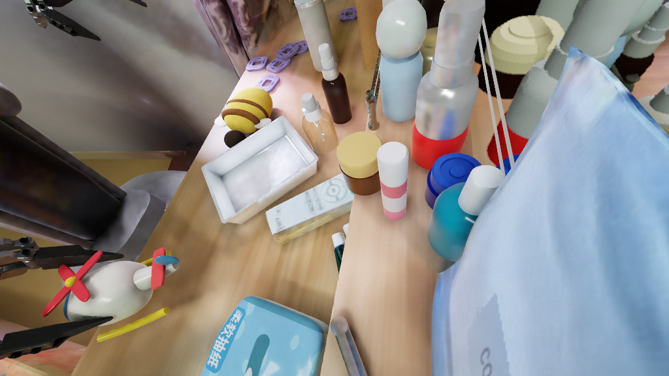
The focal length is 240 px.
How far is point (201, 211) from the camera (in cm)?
35.9
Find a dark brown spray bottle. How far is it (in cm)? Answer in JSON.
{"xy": [330, 90], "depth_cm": 32.9}
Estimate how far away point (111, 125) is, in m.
1.32
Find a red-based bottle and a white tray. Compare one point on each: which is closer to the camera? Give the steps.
Red-based bottle: pixel (448, 93), depth ≈ 13.7 cm
White tray: pixel (278, 157), depth ≈ 37.6 cm
Depths: 13.7 < 37.6
Closer to the camera: red-based bottle
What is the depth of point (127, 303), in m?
0.22
